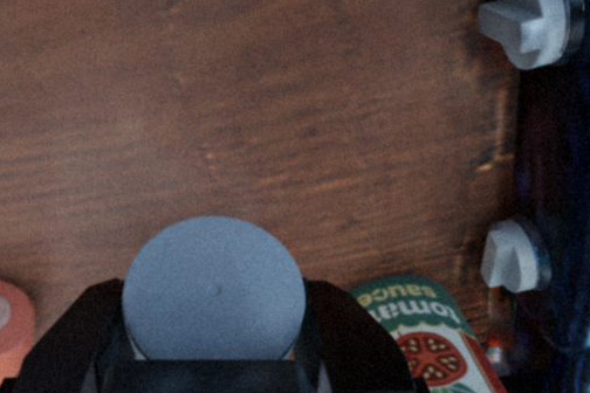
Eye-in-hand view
find the forward offset of the stove knob at (539, 0) from the fingertips along the gripper's pointing direction
Answer in cm.
Only counting the approach direction, the stove knob at (539, 0) is forward of the fingertip plane by 3.2 cm.
Which way is the stove knob at (539, 0), left or right of the gripper jaws?
Horizontally, the stove knob at (539, 0) is offset from the gripper to the right.
